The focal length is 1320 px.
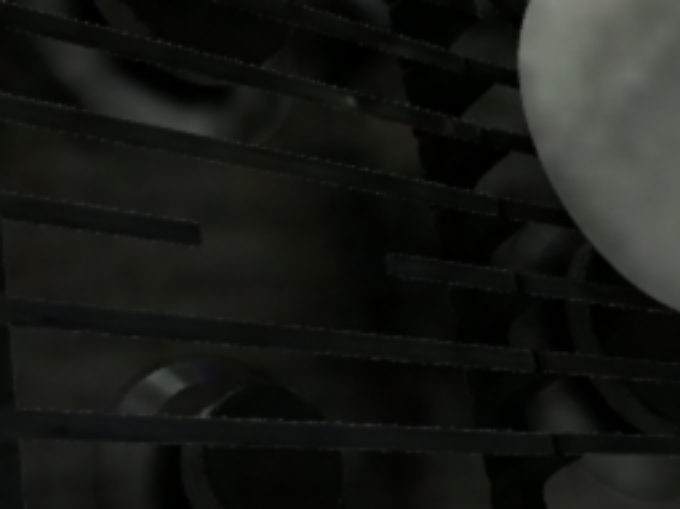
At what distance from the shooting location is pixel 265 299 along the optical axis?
1.770 feet

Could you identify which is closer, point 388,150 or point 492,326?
point 492,326

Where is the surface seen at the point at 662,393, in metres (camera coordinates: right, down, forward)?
(0.153, 0.066, 0.615)

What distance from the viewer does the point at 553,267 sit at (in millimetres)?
648

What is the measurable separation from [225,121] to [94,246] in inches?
3.52

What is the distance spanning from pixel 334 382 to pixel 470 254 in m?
0.084

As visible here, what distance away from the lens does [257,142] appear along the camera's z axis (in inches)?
22.62

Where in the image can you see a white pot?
(670,166)

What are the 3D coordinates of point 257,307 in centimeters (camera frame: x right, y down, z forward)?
(-3.3, 2.2, 53.5)

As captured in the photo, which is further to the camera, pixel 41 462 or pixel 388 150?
pixel 388 150

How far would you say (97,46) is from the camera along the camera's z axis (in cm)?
45.8

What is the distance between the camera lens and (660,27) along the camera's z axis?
504 millimetres

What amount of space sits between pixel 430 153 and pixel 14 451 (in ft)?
0.835

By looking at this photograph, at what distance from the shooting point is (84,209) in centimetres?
42.4

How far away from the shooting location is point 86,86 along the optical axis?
1.734 ft

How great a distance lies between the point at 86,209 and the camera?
425 millimetres

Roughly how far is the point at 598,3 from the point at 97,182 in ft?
0.694
